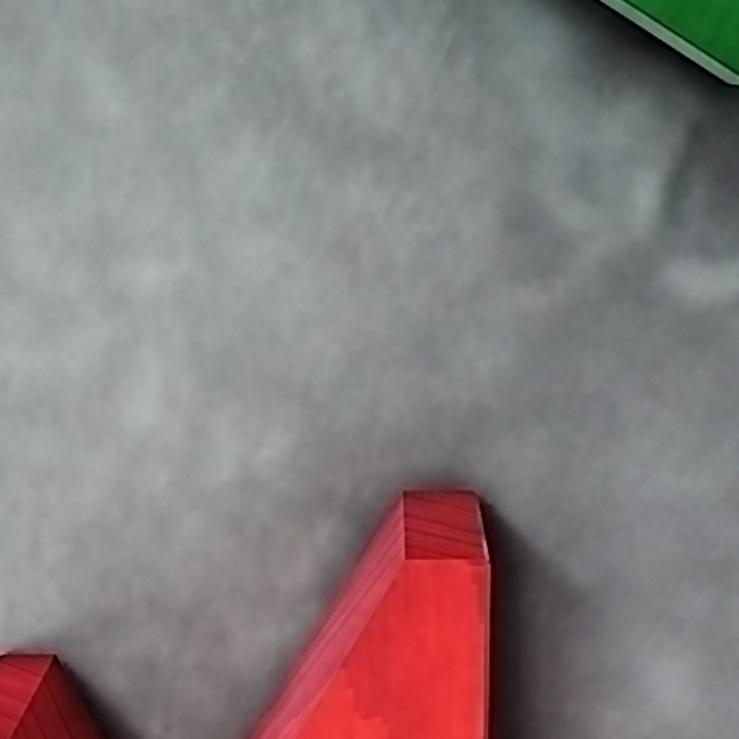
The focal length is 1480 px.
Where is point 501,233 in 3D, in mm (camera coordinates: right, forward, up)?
(11, 121, 11)

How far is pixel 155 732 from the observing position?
0.431ft

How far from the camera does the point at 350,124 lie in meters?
0.120

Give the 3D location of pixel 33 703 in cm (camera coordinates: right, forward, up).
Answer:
(-2.8, 12.1, -2.7)

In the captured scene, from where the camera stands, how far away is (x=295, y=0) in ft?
0.386

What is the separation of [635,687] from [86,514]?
5.0 centimetres

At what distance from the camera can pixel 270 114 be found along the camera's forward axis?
0.392ft

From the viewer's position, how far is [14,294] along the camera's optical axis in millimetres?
123

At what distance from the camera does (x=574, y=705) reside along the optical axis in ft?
0.427

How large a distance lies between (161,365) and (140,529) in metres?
0.015

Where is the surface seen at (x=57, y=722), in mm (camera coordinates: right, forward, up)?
(-26, 123, -30)

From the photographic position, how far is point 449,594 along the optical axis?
0.357ft

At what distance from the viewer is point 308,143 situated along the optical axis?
0.393 feet

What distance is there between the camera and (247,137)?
4.72 inches
